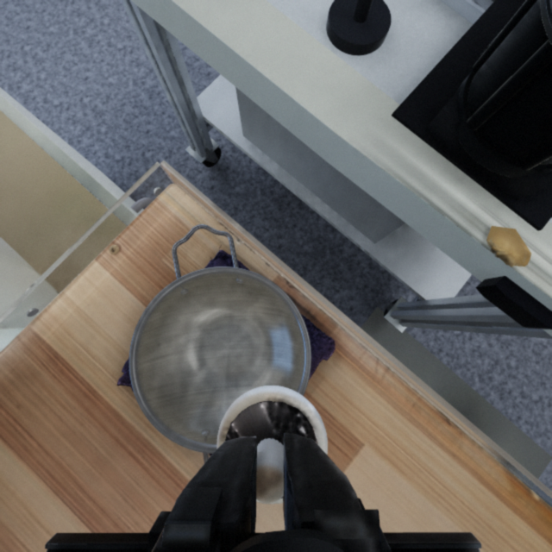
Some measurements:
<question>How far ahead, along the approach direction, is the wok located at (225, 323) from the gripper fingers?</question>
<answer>0.077 metres</answer>
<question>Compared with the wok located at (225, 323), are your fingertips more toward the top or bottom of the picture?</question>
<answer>bottom</answer>
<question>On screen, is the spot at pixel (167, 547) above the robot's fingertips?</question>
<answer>no</answer>
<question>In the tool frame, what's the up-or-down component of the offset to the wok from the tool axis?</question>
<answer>up: 0.048 metres</answer>
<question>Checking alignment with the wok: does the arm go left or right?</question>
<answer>left</answer>
